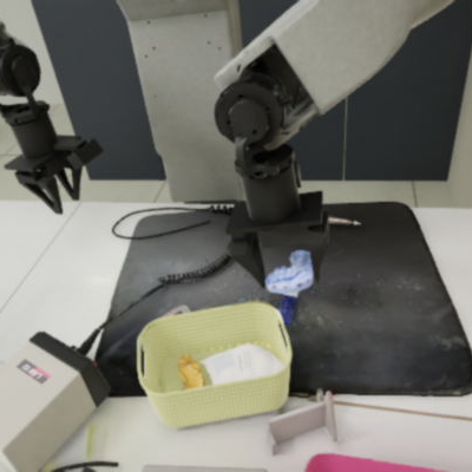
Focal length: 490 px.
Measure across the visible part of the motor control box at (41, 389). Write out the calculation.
Real size ≈ 12.0 cm
Endpoints: (12, 356), (76, 428)
Size in pixels = √((76 - 12)² + (428 - 356)²) = 96 px
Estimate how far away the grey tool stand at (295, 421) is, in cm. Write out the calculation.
Real size ≈ 7.3 cm
Endpoints: (269, 428), (334, 413)
Size in pixels = √((334 - 269)² + (428 - 413)²) = 67 px
Depth = focal length · real size / size in pixels = 490 · 7.3 / 67 = 53.4 cm
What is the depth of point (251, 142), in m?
0.465
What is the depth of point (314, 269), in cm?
55.3
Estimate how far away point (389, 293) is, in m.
0.709
